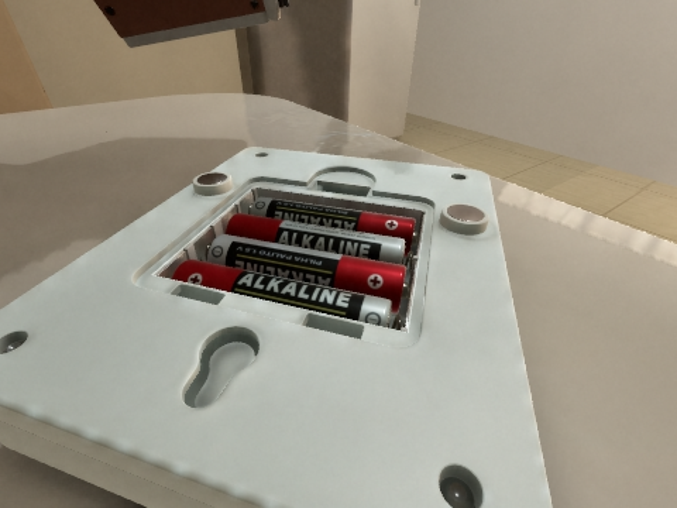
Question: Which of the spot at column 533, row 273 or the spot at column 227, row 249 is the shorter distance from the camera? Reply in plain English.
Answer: The nearer to the camera, of the spot at column 533, row 273 and the spot at column 227, row 249, is the spot at column 227, row 249.

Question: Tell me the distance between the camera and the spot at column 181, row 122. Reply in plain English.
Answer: From where the picture was taken, the spot at column 181, row 122 is about 0.251m away.

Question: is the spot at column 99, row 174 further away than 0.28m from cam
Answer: nope

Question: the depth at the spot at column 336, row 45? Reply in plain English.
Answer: The spot at column 336, row 45 sits 0.455m from the camera.

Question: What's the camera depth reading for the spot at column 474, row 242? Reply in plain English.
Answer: The depth of the spot at column 474, row 242 is 0.073m.

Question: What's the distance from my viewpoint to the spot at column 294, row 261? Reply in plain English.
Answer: Along the camera's viewing axis, the spot at column 294, row 261 is 0.071m out.

